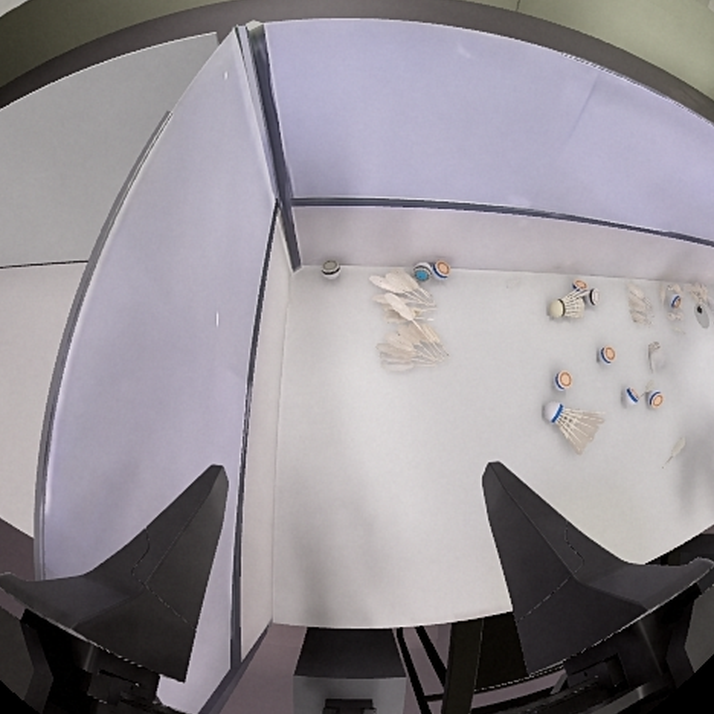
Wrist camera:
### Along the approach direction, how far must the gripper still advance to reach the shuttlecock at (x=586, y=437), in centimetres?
Around 18.1 centimetres

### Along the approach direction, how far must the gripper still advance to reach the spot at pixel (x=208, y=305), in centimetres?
Around 12.5 centimetres

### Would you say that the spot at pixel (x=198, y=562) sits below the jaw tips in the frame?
Yes

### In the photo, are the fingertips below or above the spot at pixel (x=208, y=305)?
Below

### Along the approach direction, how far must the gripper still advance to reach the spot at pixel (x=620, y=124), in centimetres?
Around 23.0 centimetres

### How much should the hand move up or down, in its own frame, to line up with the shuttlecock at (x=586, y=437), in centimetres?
Down 19.5 centimetres

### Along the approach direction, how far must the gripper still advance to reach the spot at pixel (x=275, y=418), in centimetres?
Around 24.0 centimetres

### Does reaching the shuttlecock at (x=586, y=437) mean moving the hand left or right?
Right

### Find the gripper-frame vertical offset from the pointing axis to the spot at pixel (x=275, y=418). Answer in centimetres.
Down 18.7 centimetres

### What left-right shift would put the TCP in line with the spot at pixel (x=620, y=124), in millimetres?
Right 284 millimetres

